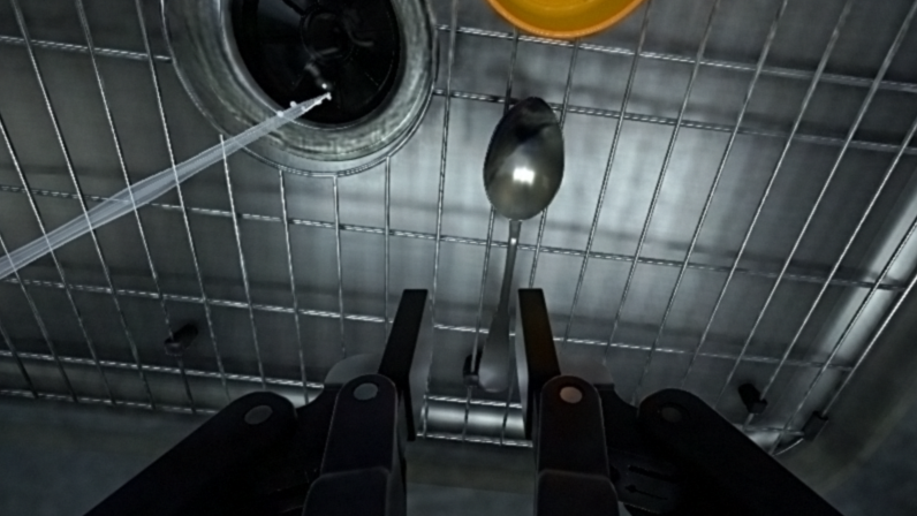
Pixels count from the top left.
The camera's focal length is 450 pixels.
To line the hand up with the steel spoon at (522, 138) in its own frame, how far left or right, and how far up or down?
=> right 0.021 m; up 0.030 m
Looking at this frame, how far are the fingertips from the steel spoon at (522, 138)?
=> 0.106 m
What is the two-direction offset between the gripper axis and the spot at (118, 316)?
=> left 0.235 m; down 0.091 m
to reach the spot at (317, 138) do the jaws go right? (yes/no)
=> no
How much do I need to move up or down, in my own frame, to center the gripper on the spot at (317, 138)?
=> up 0.021 m
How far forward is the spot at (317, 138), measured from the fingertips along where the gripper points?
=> 0.138 m
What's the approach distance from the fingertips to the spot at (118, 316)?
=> 0.129 m
